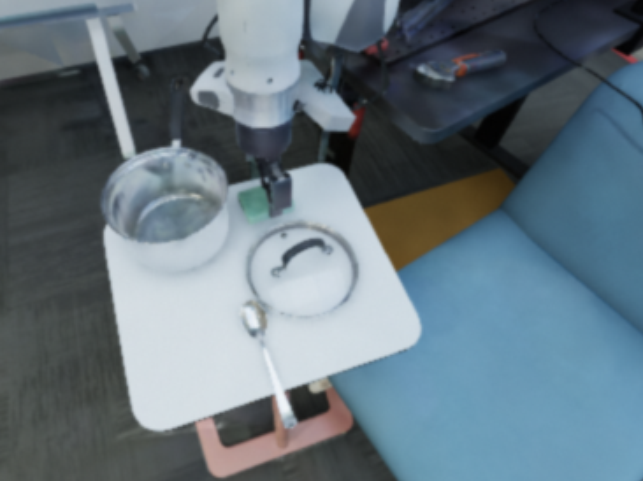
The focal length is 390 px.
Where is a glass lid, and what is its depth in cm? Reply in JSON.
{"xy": [296, 260], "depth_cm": 56.7}
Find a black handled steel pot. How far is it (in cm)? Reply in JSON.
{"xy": [190, 218], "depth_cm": 64.0}
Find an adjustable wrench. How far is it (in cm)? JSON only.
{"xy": [441, 78], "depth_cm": 58.8}
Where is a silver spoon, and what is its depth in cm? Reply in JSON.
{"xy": [253, 322], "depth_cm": 54.7}
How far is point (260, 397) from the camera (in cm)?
49.7
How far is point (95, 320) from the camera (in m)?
1.22
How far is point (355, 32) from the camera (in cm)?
42.5
